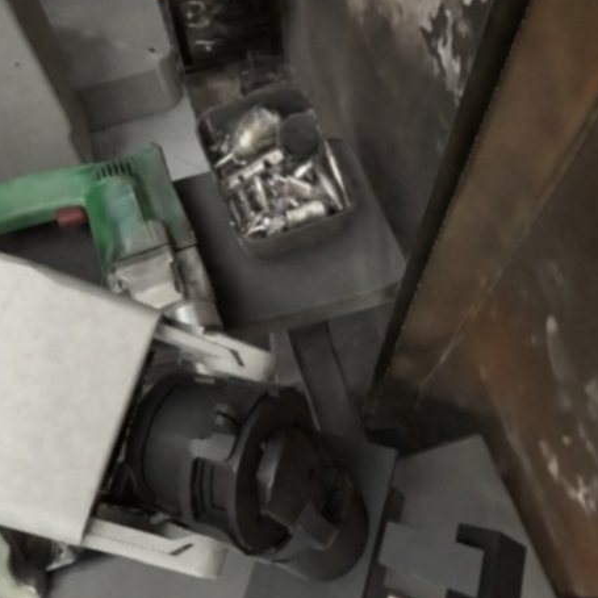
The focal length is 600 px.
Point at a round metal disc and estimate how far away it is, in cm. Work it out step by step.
Pixel: (296, 142)
Edge pixels: (285, 119), (315, 149)
Size in the image = sqrt((315 - 285)^2 + (149 - 119)^2) = 42 px
Actual size ≈ 4.1 cm
Depth = focal length * actual size / size in the image = 600 * 4.1 / 42 = 58.6 cm
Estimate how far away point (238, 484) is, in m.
0.223
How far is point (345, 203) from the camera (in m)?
0.547
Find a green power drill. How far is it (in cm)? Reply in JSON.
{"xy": [172, 279], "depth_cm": 48.3}
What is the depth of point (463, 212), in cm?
38.3
